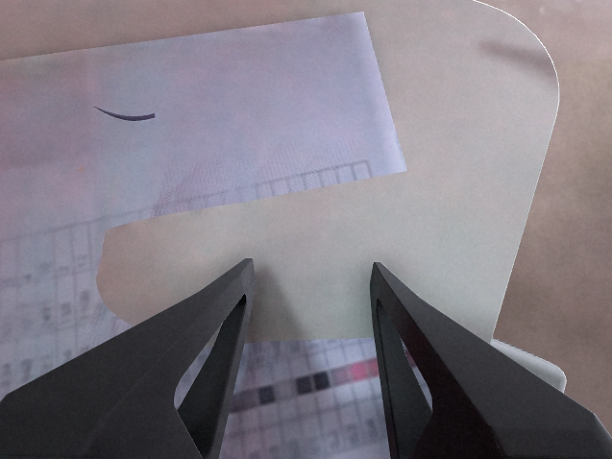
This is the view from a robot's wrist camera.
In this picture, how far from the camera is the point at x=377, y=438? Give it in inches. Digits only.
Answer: 4.2
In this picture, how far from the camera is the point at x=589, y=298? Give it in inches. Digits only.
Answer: 37.8
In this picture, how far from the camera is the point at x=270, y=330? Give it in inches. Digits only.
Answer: 4.7
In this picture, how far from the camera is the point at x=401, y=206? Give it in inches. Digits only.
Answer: 5.0
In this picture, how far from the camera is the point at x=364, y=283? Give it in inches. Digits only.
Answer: 4.7
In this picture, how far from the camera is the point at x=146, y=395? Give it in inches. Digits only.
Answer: 2.0
